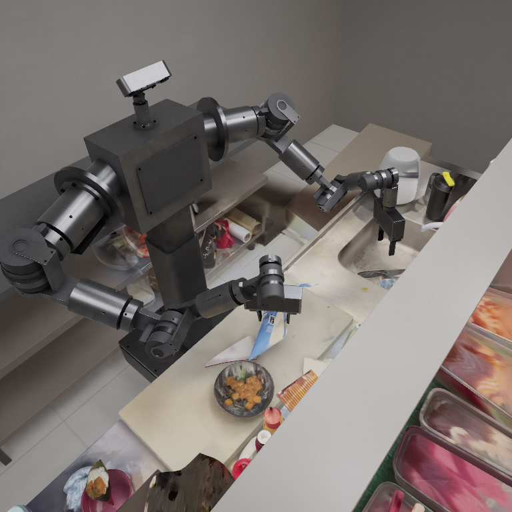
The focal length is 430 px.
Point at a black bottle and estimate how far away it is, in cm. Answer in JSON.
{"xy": [439, 194], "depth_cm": 177.2}
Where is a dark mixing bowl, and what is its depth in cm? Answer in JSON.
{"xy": [240, 411], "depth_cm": 122.2}
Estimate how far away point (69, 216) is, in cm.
112.6
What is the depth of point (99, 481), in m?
1.041
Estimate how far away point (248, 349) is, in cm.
137.5
